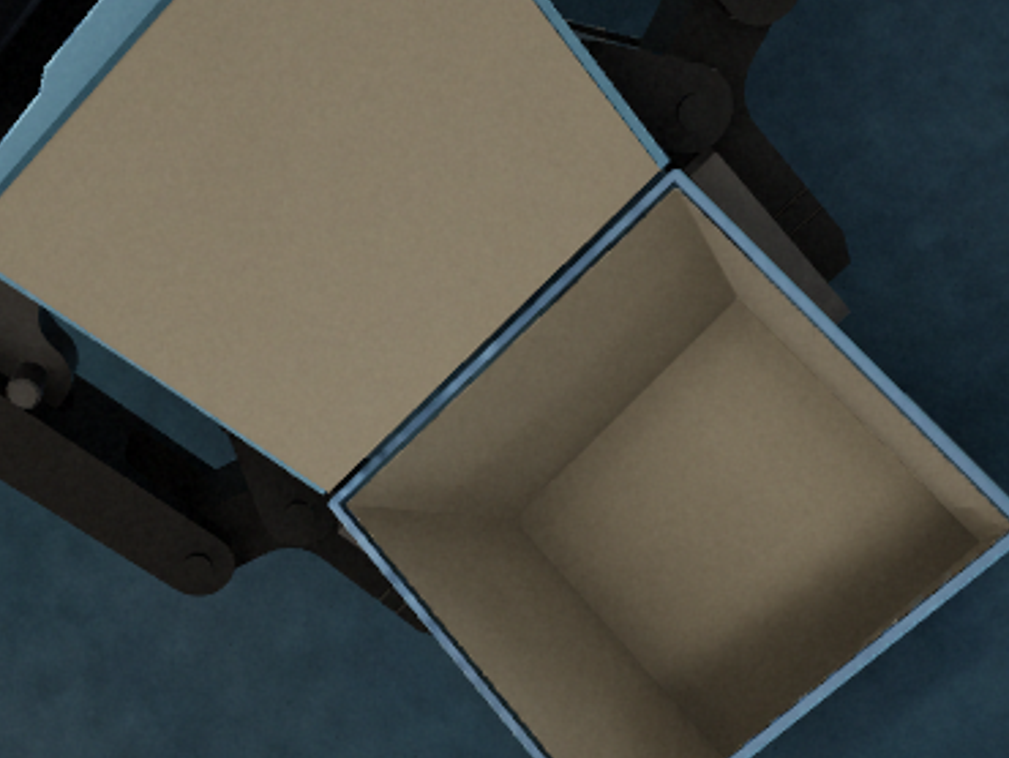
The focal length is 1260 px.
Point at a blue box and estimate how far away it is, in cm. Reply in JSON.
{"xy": [636, 522], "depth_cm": 26.0}
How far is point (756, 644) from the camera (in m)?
0.252
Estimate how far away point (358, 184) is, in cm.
15.9
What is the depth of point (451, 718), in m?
0.301
